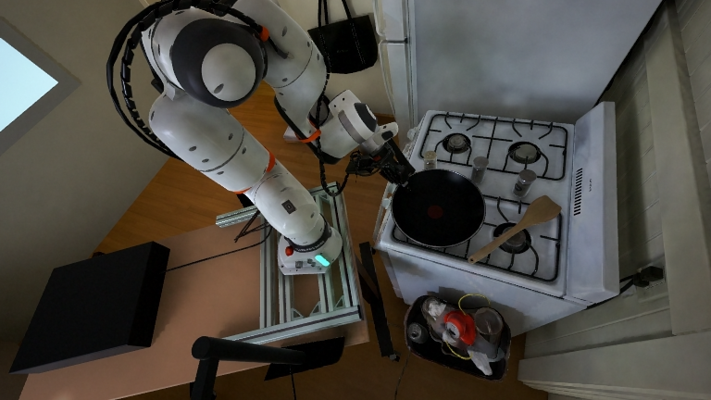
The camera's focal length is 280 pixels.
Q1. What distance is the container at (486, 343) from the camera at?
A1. 94.5cm

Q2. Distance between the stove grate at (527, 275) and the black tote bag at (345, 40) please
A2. 182.1cm

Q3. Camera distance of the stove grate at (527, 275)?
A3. 76.3cm

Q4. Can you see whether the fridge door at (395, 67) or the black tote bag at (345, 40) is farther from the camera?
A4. the black tote bag

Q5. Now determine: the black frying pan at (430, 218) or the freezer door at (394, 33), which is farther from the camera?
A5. the freezer door

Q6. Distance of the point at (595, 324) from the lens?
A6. 80.9cm

